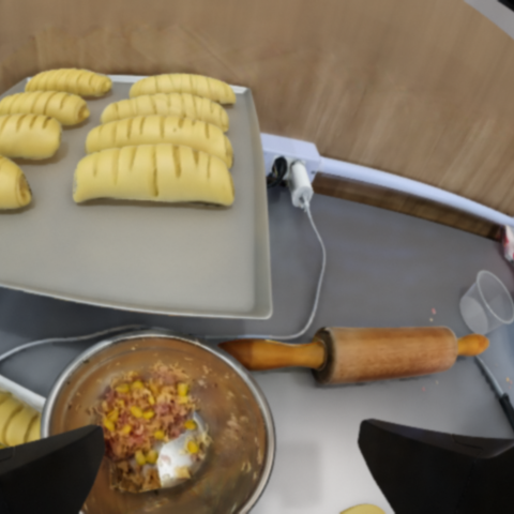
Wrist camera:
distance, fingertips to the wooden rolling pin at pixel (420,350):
298 mm
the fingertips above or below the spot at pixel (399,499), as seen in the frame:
above
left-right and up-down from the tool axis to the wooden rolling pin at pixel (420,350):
right 223 mm, down 28 mm
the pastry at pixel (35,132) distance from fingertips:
289 mm
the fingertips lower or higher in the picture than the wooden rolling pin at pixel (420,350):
lower
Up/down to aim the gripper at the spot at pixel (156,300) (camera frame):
up
